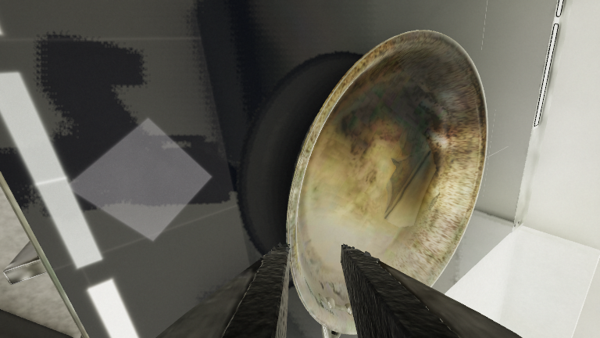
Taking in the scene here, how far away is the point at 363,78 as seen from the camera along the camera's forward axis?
6.23 inches

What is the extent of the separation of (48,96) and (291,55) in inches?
4.17

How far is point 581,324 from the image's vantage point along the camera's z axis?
444 millimetres

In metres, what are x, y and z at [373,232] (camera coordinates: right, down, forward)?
(0.062, 0.054, 0.211)

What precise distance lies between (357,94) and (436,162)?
0.12m

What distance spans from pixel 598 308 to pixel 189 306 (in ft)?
2.15

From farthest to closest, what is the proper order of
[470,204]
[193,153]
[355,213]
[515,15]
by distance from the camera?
[515,15] > [470,204] > [355,213] > [193,153]

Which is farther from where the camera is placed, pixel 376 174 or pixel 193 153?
pixel 376 174

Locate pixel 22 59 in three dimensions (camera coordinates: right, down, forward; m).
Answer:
(-0.095, -0.037, 0.085)

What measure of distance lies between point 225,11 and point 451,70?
0.16 metres

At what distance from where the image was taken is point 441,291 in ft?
1.07

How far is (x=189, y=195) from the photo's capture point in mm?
124

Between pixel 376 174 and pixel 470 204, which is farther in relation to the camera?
pixel 470 204

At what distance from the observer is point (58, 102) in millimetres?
92

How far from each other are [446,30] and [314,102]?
149mm

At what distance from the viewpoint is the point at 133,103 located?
0.10 meters

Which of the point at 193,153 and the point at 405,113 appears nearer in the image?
the point at 193,153

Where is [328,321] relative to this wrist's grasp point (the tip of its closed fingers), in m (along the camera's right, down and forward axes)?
(0.010, 0.056, 0.039)

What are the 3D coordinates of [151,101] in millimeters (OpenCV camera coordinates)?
(-64, -29, 107)

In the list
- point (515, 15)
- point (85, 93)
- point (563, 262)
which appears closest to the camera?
point (85, 93)

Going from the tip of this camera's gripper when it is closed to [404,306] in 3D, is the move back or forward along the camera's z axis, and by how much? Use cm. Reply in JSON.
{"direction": "back", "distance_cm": 5.5}

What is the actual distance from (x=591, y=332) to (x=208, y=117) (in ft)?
2.34

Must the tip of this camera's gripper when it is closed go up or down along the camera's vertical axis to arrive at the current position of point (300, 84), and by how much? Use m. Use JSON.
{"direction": "up", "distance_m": 0.086}

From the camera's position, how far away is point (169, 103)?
0.364 feet

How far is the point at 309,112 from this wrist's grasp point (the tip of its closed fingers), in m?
0.08

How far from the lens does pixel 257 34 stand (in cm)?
12.5

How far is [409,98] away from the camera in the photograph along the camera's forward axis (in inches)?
7.76
